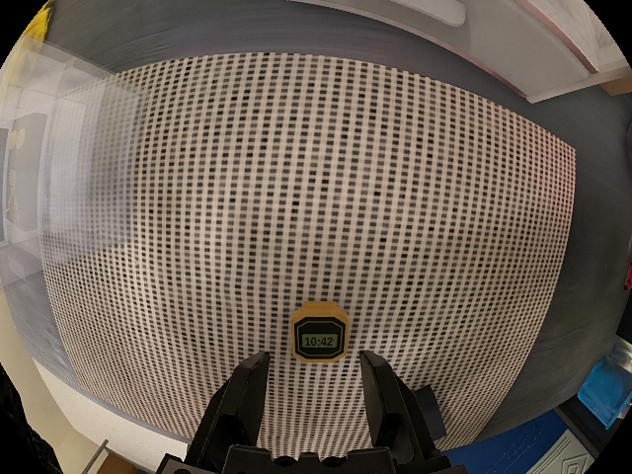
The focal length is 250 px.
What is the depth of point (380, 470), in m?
0.032
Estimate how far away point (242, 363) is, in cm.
9.4
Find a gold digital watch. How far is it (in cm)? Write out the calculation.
Pixel: (328, 325)
Edge pixels: (291, 331), (348, 331)
Size in pixels = 348 - 291 = 57 px
True size ≈ 3.1 cm
Distance = focal length × true size / size in pixels = 250 × 3.1 / 57 = 13.6 cm
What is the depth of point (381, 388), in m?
0.075
